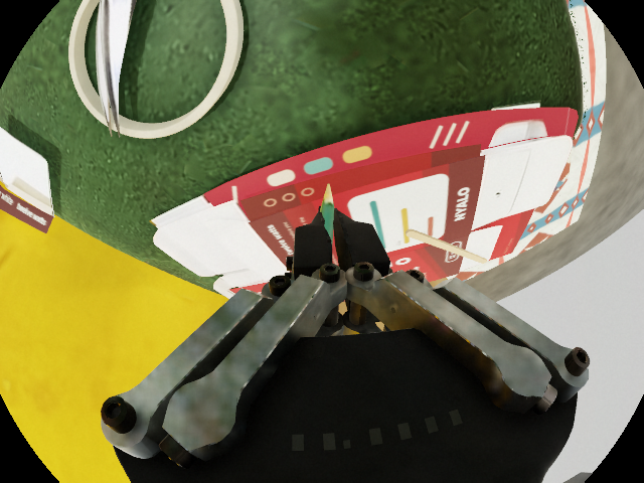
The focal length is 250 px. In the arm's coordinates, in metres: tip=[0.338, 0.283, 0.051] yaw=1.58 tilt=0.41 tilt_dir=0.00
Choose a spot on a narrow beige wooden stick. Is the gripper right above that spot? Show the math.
Narrow beige wooden stick: at (452, 248)
Spot straight below the gripper: (325, 201)
Error right in the image ≈ 0.095 m
Error up in the image ≈ -0.036 m
Image right, in the arm's axes = (cos(yaw), sin(yaw)) = (cos(1.58), sin(1.58)) = (-0.009, 1.000)
Image up, in the arm's axes = (-sin(yaw), cos(yaw)) = (-1.000, -0.009)
Move = error right × image right + error up × image up = 0.095 × (-0.009, 1.000) + (-0.036) × (-1.000, -0.009) = (0.035, 0.095) m
New position = tip + move = (0.338, 0.283) + (0.035, 0.095) = (0.373, 0.378) m
Distance to move = √(0.035² + 0.095²) = 0.101 m
Lined up (within 0.02 m)? 0.101 ≥ 0.02, so no
